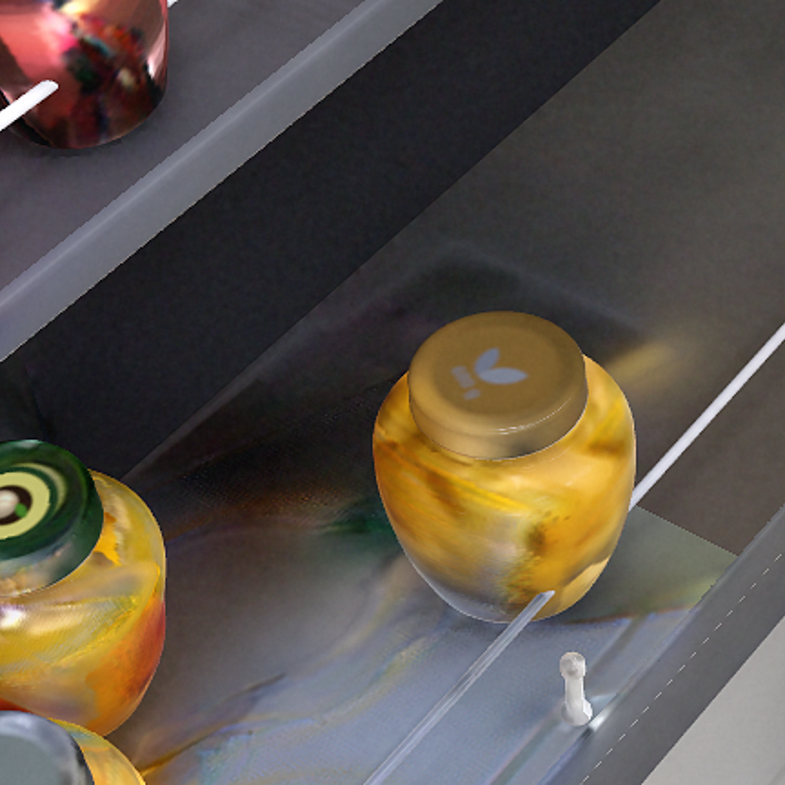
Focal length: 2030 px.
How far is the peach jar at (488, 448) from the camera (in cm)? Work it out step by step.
True size ≈ 13.7 cm
Edge pixels: (409, 369), (604, 565)
Size in the image = √((604 - 409)² + (565 - 369)²) = 276 px
Depth = focal length · true size / size in the image = 2030 · 13.7 / 276 = 100.8 cm
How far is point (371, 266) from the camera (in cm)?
122.6
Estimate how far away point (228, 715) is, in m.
1.007
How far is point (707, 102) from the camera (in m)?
1.282
